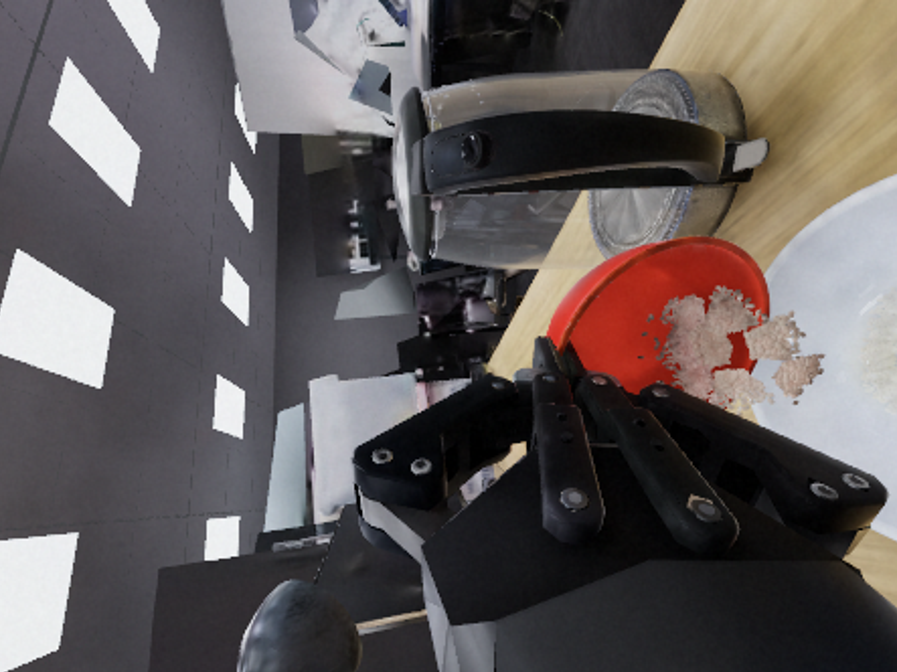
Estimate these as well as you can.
Prompt: Going 30 millimetres along the direction the fingers point: short of the grains at pixel 715,353 still? Answer in JSON.
Response: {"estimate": false}

Prompt: Relative to the gripper's current aim, how far over and up or down is the clear glass kettle at pixel 679,132 (millimetres)? Answer in JSON. Count right and down as positive.
Response: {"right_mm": 68, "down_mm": -93}

Prompt: Compared with the jaws, is the grains at pixel 715,353 on the left or the right? Answer in JSON.
Response: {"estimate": "right"}

Prompt: What is the projected distance from the fingertips to the clear glass kettle at pixel 679,132 along the approach direction (millimetres)? Answer in JSON.
Response: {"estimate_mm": 79}

